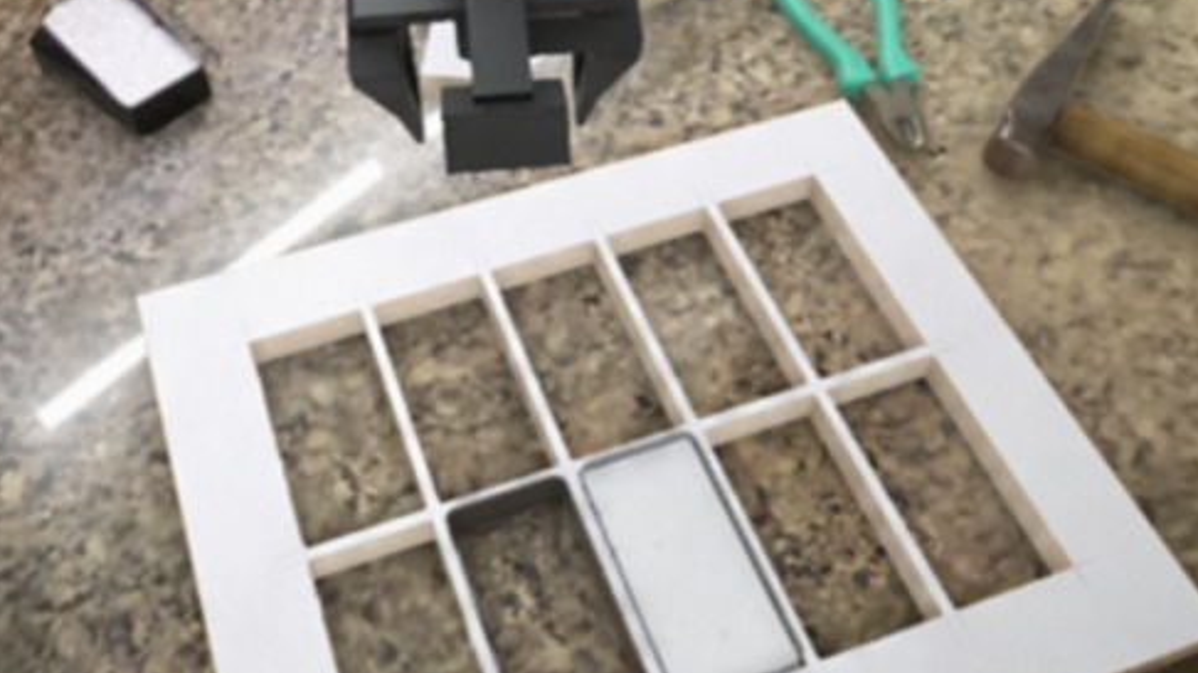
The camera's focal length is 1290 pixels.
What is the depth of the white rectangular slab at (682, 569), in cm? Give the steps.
Real size ~ 4.8 cm
Endpoints: (634, 591), (741, 544)
Size in pixels = sqrt((741 - 634)**2 + (591 - 544)**2) = 117 px
Distance = focal length * real size / size in pixels = 1290 * 4.8 / 117 = 52.9 cm
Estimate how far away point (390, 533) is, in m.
0.52
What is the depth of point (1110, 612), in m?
0.49
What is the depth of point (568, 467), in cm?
53.5
